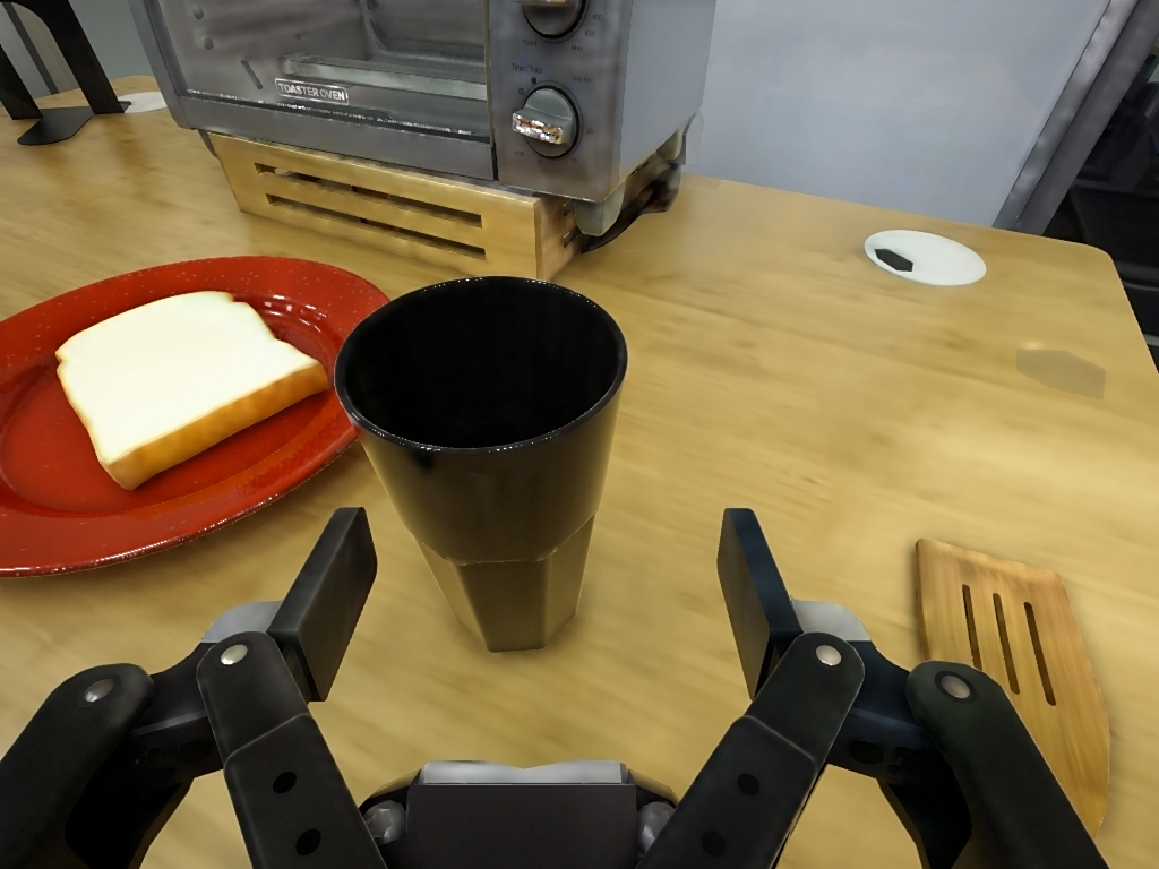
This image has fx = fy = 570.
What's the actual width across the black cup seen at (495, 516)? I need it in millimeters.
69 mm
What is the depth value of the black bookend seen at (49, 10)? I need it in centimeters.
62.4 cm
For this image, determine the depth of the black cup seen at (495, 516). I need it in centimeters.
14.4 cm
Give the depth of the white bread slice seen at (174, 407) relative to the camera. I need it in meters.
0.288 m
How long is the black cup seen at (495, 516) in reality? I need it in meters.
0.109 m
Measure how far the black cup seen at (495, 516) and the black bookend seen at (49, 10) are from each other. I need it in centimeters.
88.3 cm
